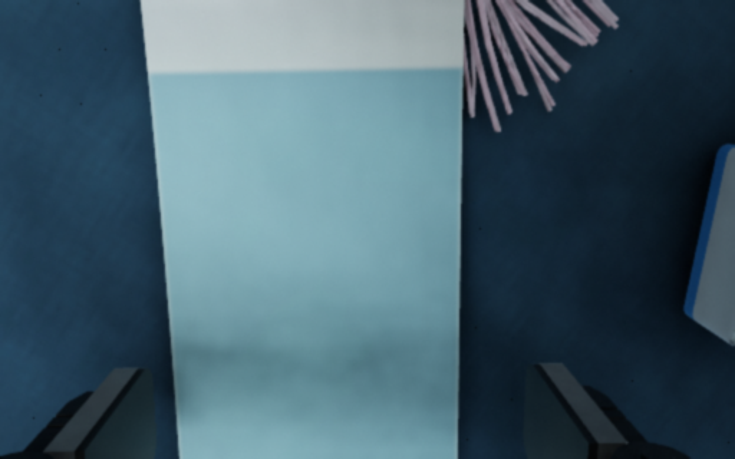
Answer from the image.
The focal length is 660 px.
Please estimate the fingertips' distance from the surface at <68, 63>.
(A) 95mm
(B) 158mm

A

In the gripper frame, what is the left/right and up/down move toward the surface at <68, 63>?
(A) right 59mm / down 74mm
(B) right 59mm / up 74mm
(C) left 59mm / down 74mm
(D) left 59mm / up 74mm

D

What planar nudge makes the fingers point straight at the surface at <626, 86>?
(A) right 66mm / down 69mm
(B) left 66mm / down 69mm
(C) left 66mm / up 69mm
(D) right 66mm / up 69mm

D

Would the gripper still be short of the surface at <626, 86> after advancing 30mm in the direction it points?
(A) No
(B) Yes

A

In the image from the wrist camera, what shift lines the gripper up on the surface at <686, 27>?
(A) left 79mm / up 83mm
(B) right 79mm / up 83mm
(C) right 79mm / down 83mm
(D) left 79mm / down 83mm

B

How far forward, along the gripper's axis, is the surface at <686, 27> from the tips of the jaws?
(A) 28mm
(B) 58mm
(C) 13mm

C

